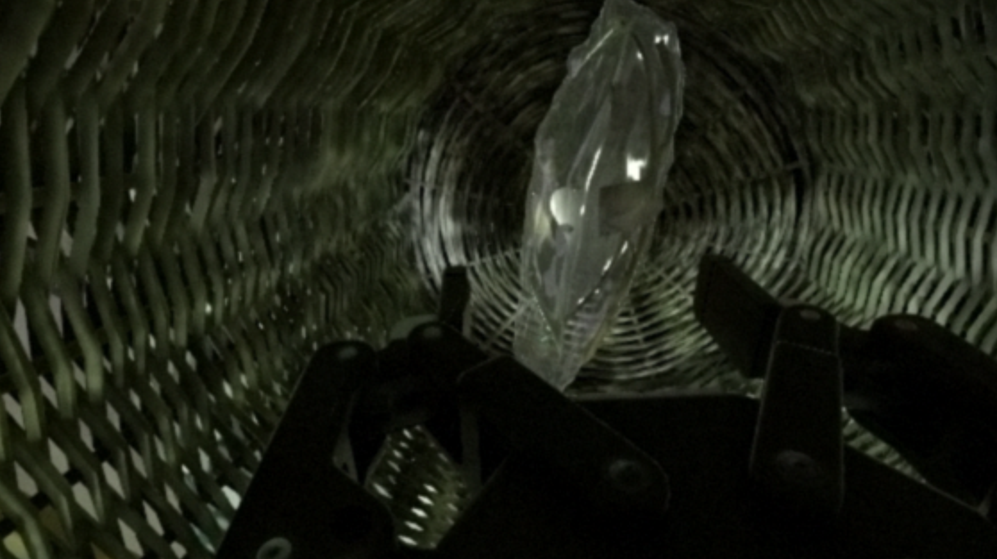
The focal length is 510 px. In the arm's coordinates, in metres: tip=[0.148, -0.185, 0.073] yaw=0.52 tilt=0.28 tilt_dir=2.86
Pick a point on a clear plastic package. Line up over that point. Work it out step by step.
Clear plastic package: pixel (576, 250)
Where the gripper would land: (577, 261)
Gap right in the picture ≈ 0.000 m
Gap up in the picture ≈ 0.004 m
Picture right, in the arm's axes = (cos(yaw), sin(yaw)) = (cos(0.52), sin(0.52)) = (0.868, 0.497)
Picture up, in the arm's axes = (-sin(yaw), cos(yaw)) = (-0.497, 0.868)
Move = gap right × picture right + gap up × picture up = 0.000 × (0.868, 0.497) + 0.004 × (-0.497, 0.868) = (-0.002, 0.003) m
Goal = tip + move = (0.148, -0.185) + (-0.002, 0.003) = (0.146, -0.182) m
Distance to move = √((-0.002)² + 0.003²) = 0.004 m
Lined up before the move (within 0.02 m)? 0.004 < 0.02, so yes
